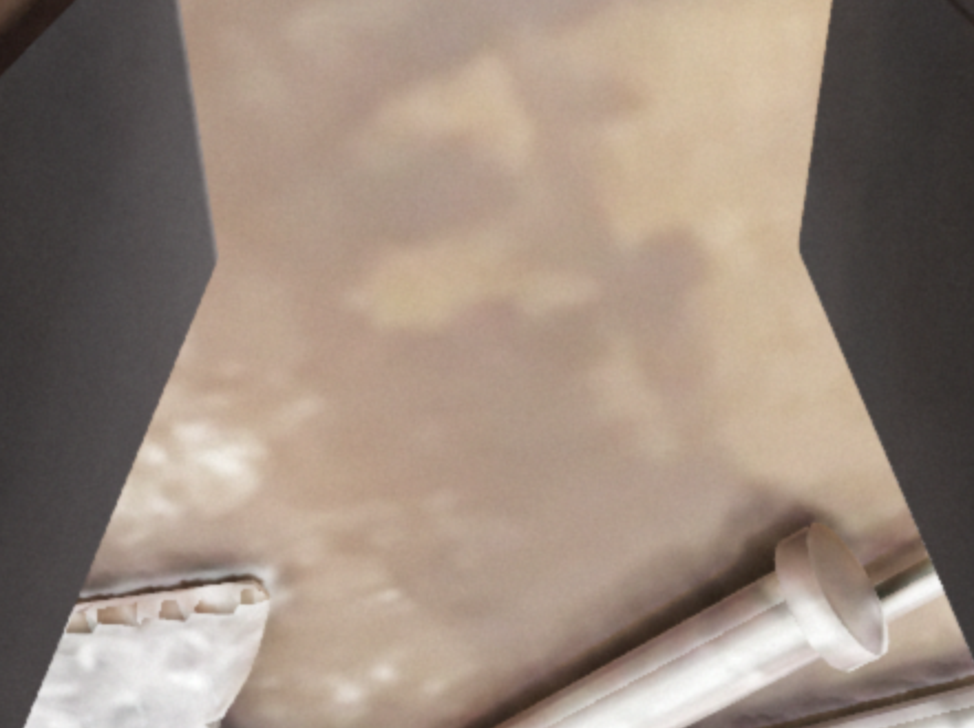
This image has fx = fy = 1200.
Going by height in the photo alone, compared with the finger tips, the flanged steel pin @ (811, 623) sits lower.
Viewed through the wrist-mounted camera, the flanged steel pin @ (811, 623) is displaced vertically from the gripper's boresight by 4.7in down.
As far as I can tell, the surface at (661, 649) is 9.0in from the camera.
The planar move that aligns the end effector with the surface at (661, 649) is 1.2in right and 5.6in down.
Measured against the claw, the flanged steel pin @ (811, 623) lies right.
